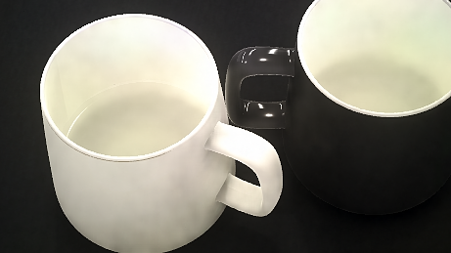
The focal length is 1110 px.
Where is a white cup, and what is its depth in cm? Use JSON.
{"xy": [111, 122], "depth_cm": 56.8}
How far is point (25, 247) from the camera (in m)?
0.564
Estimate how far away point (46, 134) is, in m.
0.517
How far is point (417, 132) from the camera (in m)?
0.509
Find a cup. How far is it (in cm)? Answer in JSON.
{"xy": [377, 109], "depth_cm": 59.9}
